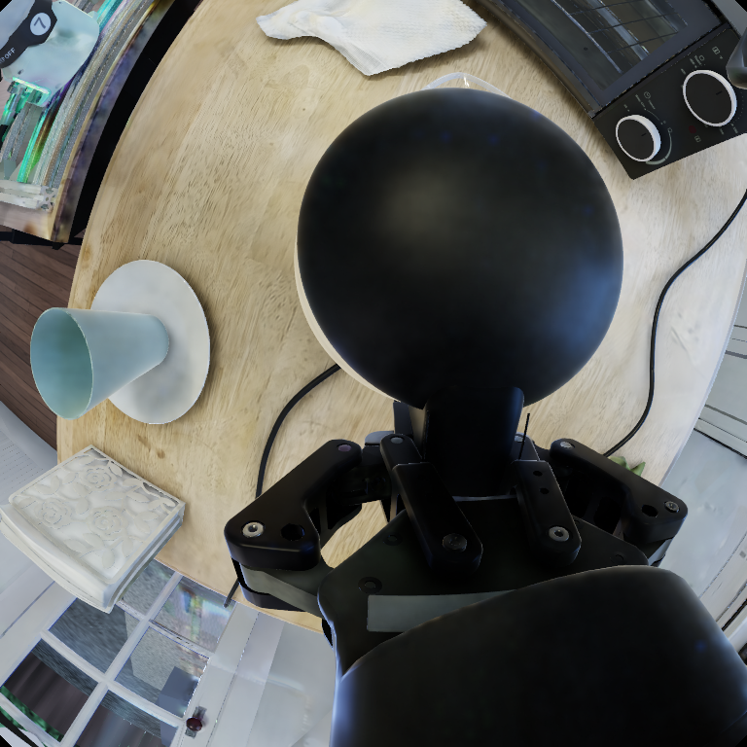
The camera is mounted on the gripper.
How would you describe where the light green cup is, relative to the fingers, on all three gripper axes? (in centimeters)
Head 23 cm to the left, 3 cm up and 5 cm forward.
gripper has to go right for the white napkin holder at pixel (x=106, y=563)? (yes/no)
no
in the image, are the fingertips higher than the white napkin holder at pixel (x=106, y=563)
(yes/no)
Yes.
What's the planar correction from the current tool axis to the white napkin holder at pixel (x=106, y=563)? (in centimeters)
The in-plane displacement from the gripper axis to the white napkin holder at pixel (x=106, y=563) amounts to 28 cm to the left and 17 cm down.
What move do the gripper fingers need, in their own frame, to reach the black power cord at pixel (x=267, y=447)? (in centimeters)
14 cm to the left, 10 cm down and 14 cm forward to get there.
